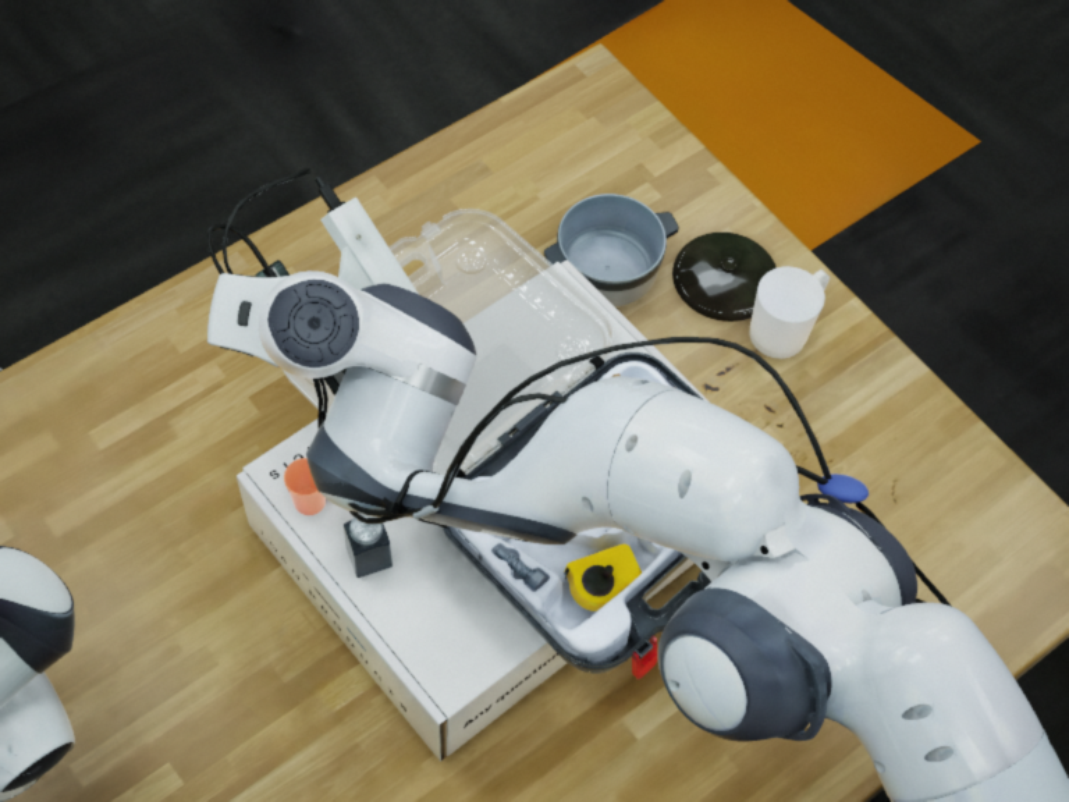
please estimate depth for the black pot lid at pixel (721,279)
Answer in m. No need to be exact.

Its depth is about 1.8 m.

Measure longest side of the white round container at pixel (784,312). Answer in m. No need to be exact.

Estimated 0.1 m.

Does the white round container at pixel (784,312) measure less than 0.1 m from side to side? Answer yes or no.

Yes.

Estimate depth: the yellow toy tape measure. Answer in m. No need to be exact.

It's 1.4 m away.

